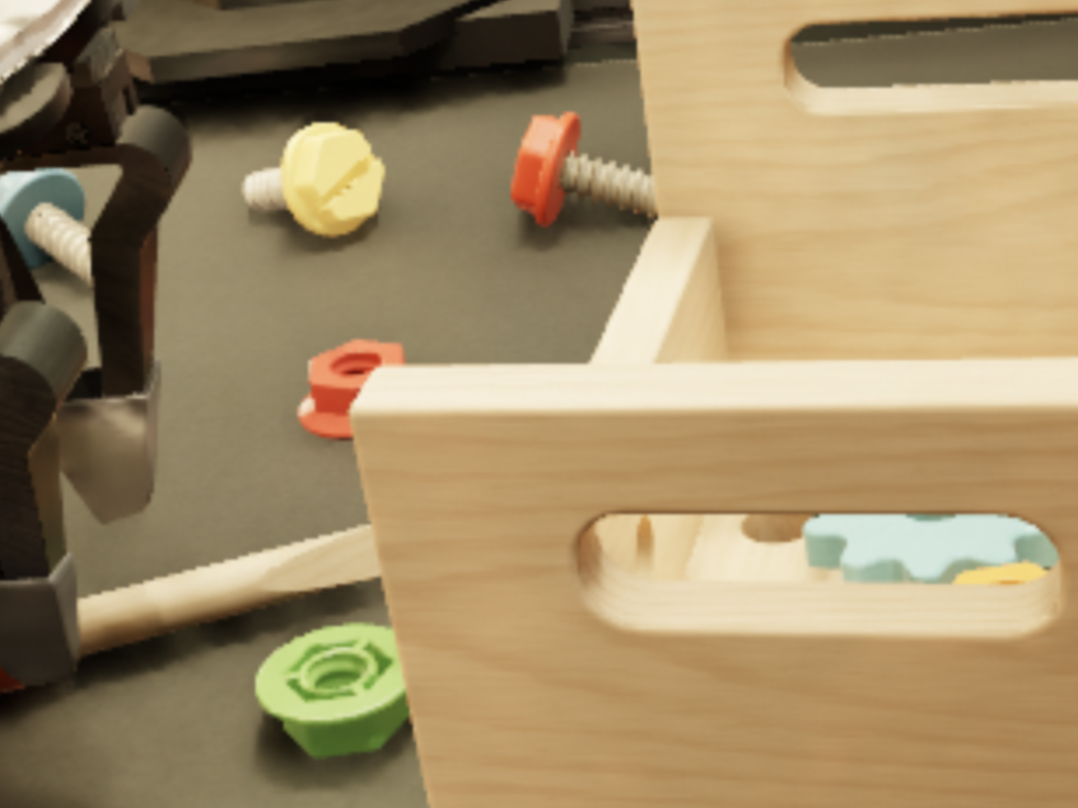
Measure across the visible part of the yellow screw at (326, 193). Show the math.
Actual span: about 3.2 cm
Edges: (287, 148), (354, 226)
Apparent span = sqrt((354 - 287)^2 + (226 - 148)^2) = 103 px
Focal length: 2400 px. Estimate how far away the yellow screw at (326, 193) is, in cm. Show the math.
Depth = focal length * actual span / apparent span = 2400 * 3.2 / 103 = 74.6 cm
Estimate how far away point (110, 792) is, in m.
0.492
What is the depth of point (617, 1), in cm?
81.6
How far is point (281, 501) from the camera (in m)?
0.585
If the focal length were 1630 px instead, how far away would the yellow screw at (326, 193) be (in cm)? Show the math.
Depth = focal length * actual span / apparent span = 1630 * 3.2 / 103 = 50.6 cm
